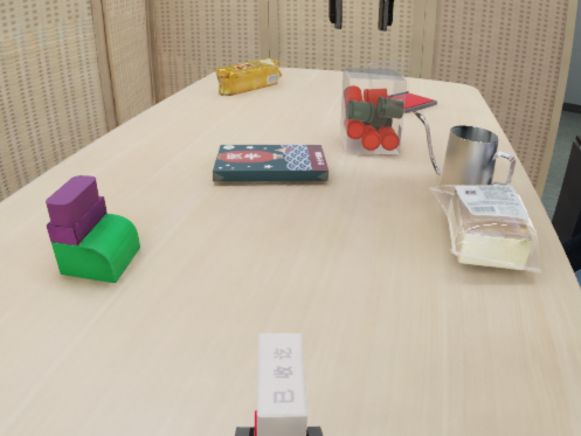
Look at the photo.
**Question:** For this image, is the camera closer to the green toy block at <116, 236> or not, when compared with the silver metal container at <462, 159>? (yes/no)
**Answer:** Yes.

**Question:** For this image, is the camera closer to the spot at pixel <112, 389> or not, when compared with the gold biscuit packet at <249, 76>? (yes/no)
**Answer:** Yes.

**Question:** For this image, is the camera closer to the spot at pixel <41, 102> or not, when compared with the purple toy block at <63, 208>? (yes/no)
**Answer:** No.

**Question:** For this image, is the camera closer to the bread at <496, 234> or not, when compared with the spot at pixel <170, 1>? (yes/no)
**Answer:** Yes.

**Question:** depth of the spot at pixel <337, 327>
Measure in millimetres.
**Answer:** 359 millimetres.

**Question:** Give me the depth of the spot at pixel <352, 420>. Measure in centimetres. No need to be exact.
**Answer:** 28 centimetres.

